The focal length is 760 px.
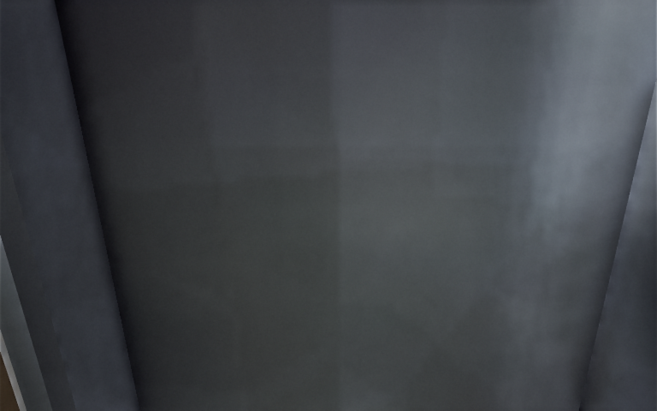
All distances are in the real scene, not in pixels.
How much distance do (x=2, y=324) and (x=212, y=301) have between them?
1.8 centimetres

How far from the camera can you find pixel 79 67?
0.157ft

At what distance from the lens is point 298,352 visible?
0.201 feet

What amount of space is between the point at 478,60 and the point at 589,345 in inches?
1.06

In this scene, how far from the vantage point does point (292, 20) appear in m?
0.046

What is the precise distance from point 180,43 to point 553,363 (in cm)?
3.9

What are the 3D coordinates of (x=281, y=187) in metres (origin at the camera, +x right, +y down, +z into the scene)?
(-0.003, -0.001, 0.053)

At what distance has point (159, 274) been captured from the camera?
5.7cm

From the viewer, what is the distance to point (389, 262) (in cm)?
5.6

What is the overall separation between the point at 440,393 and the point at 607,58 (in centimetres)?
3.1

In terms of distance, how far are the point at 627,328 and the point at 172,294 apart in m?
0.034

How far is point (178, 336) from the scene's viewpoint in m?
0.060

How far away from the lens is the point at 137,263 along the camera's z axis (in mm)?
56

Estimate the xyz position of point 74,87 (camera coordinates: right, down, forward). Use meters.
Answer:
(-0.016, -0.008, 0.049)

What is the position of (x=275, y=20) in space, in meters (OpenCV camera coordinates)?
(-0.003, -0.011, 0.046)

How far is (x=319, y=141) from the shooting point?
0.051 meters

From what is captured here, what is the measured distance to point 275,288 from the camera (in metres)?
0.058

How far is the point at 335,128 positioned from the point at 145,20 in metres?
0.014
